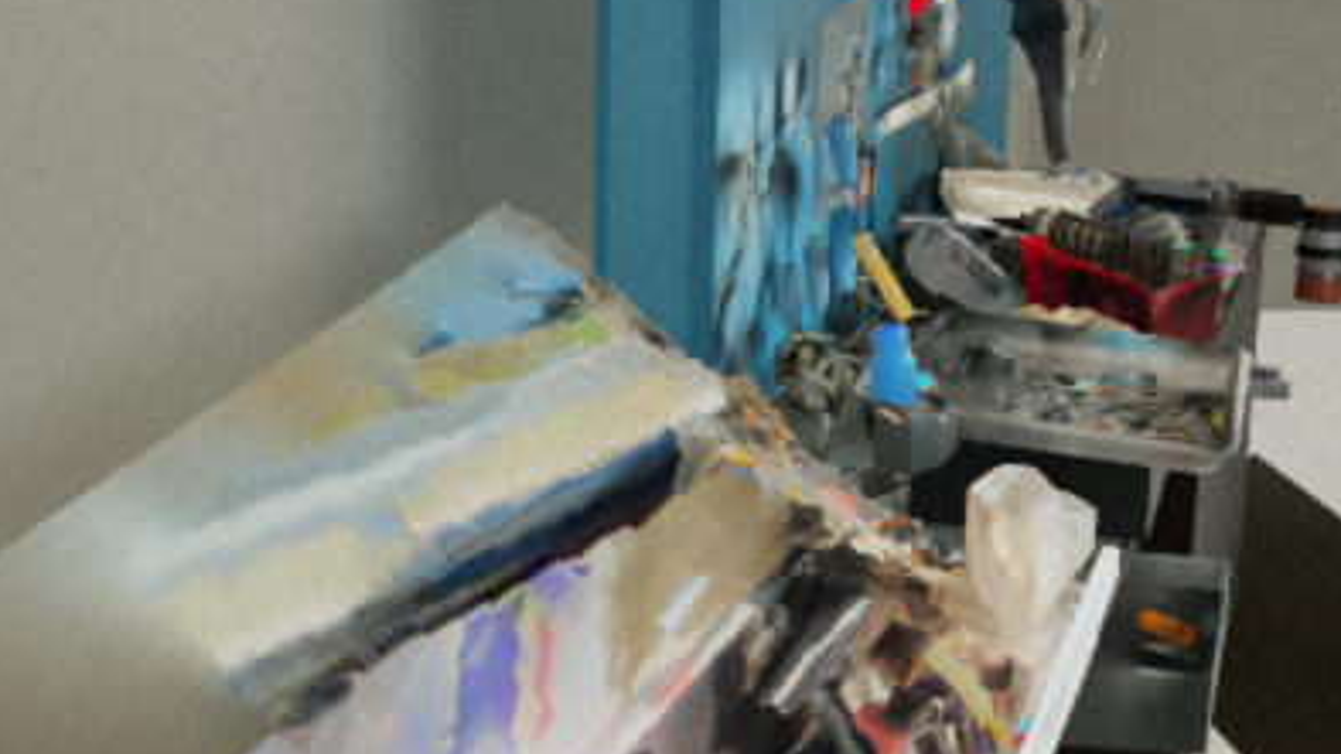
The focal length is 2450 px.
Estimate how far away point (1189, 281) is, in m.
3.267
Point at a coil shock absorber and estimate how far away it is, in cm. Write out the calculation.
Location: (1059, 233)
Edges: (1020, 216), (1203, 279)
Apparent span = √((1203 − 1020)² + (279 − 216)²) = 194 px
Actual span ≈ 27.7 cm
Distance from the camera = focal length × actual span / apparent span = 2450 × 27.7 / 194 = 349.8 cm
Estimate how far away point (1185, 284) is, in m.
3.245
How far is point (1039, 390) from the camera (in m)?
2.743
